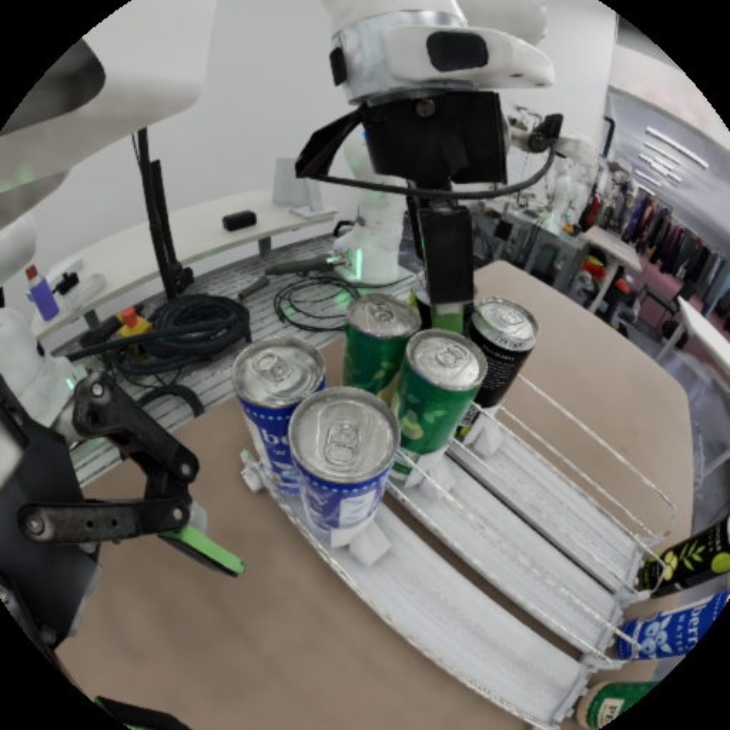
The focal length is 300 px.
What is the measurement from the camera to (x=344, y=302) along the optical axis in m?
0.703

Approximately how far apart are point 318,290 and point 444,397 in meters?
0.631

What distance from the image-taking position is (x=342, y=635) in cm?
15.9

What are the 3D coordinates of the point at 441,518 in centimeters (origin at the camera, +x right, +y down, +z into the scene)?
(6.5, 13.2, 22.8)

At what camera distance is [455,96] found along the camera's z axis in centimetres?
11.3

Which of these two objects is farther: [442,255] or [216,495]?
[216,495]

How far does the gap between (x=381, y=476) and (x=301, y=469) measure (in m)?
0.036

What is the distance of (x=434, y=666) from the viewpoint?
5.53 inches

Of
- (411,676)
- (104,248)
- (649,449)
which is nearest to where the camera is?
(411,676)

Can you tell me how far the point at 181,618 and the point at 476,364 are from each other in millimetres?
297

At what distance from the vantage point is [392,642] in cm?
15.7

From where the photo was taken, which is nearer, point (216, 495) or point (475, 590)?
point (475, 590)

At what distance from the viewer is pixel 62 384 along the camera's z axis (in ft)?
1.008

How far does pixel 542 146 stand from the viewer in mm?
133

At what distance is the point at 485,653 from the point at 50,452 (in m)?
0.287

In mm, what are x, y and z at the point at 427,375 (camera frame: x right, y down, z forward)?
(35, 6, 166)

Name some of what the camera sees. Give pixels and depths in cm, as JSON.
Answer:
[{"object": "green can", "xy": [438, 392], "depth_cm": 16.3}, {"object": "white can rack", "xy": [429, 592], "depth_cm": 18.1}, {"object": "blue can", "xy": [355, 435], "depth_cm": 13.3}]

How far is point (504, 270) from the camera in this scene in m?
0.627
